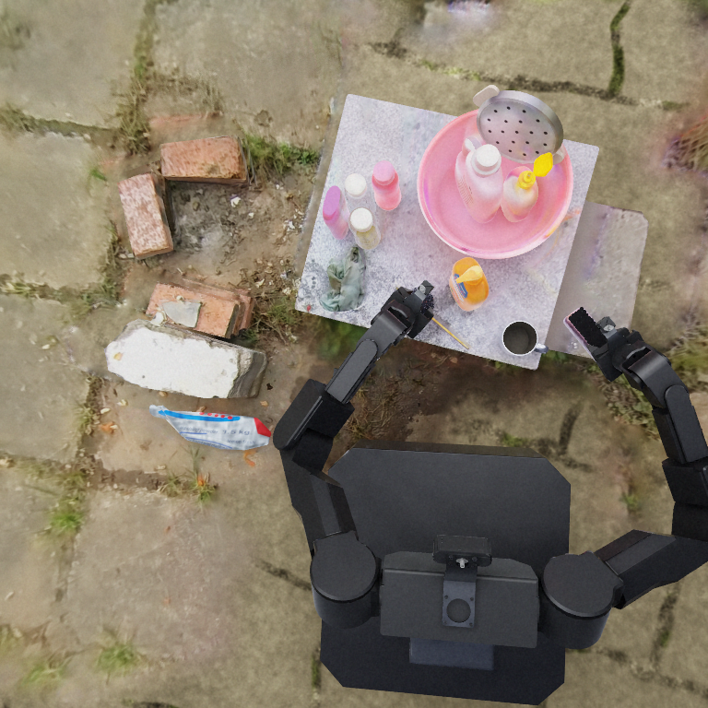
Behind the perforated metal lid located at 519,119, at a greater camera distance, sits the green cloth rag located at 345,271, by 0.8 ft.
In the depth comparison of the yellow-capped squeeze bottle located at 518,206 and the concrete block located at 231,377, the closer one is the yellow-capped squeeze bottle.
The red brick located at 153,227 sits 6.0 ft from the camera.
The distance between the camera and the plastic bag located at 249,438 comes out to 5.6 ft.
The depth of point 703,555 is 3.8 ft.
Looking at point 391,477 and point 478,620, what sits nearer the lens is point 478,620.
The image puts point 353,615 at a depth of 3.5 ft.
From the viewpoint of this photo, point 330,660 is 5.2 ft away.
